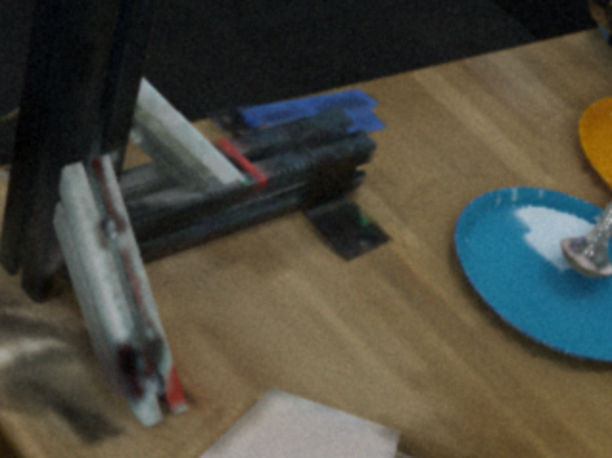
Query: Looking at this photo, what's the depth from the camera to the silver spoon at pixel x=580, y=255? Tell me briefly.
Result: Its depth is about 96.8 cm.
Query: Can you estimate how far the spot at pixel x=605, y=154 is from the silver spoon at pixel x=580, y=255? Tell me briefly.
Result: 15.4 cm
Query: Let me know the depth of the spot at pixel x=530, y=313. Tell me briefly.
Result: Somewhere near 91.2 cm.
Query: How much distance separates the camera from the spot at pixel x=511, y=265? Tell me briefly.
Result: Maybe 94.6 cm.
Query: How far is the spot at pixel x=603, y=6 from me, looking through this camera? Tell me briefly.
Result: About 110.2 cm.
